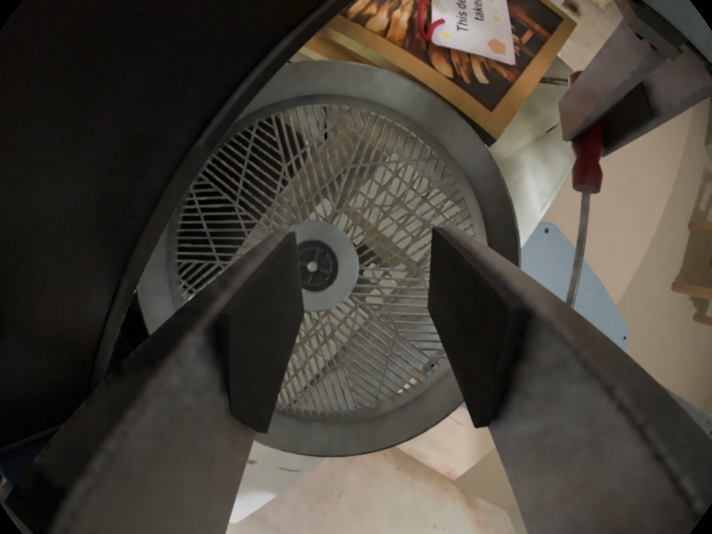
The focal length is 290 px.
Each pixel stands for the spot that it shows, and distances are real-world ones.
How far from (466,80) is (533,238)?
530 millimetres

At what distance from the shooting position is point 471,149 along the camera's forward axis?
0.231 metres

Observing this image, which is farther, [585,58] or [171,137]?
[585,58]

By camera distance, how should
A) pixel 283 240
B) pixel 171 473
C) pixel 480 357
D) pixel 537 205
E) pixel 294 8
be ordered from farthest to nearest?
pixel 537 205 > pixel 294 8 > pixel 283 240 > pixel 480 357 > pixel 171 473

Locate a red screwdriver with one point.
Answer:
(584,179)

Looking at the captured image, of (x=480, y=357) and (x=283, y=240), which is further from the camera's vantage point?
(x=283, y=240)

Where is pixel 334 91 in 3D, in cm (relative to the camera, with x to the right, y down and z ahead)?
(-2.2, -17.5, 25.7)

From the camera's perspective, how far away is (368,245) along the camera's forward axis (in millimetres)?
295

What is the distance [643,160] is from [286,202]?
162.4 cm

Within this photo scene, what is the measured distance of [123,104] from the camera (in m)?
0.097

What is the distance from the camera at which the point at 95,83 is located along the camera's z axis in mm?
76

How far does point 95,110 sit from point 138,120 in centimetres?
2.8

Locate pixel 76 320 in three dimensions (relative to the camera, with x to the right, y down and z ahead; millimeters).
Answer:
(-207, 39, 145)

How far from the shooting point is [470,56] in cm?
20.6

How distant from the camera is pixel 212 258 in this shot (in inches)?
12.35

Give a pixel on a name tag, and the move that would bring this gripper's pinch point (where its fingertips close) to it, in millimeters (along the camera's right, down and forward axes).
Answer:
(466, 35), offset (98, -213, 105)

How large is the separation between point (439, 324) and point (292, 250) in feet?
0.153

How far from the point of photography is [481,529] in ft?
2.697

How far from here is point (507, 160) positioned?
11.56 inches
